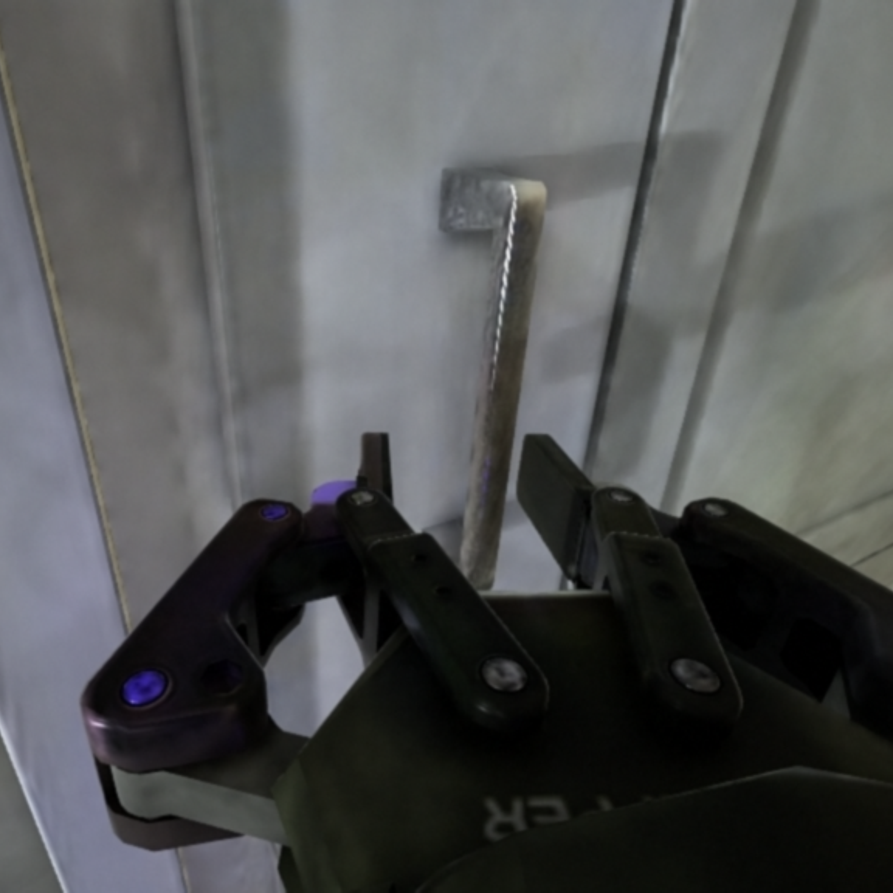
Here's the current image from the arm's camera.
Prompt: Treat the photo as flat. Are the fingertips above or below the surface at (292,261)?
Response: below

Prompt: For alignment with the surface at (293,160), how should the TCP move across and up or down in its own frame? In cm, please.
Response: left: 4.5; up: 8.1

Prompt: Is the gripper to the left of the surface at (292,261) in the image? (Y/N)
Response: N

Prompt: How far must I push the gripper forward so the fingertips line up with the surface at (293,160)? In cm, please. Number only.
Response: 1.7

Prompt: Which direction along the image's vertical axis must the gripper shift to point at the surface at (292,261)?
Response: up

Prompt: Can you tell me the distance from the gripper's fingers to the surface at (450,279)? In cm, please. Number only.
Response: 6.1

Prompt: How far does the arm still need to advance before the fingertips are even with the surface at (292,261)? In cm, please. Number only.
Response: 1.7

